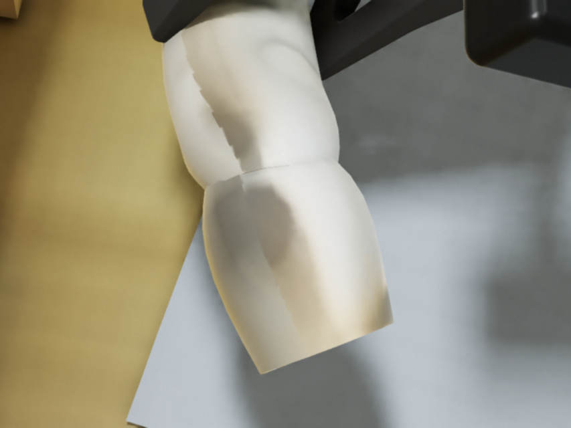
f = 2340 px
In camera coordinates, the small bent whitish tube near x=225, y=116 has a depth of 516mm.
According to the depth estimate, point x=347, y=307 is 504mm from the camera.
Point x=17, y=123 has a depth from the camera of 664mm.
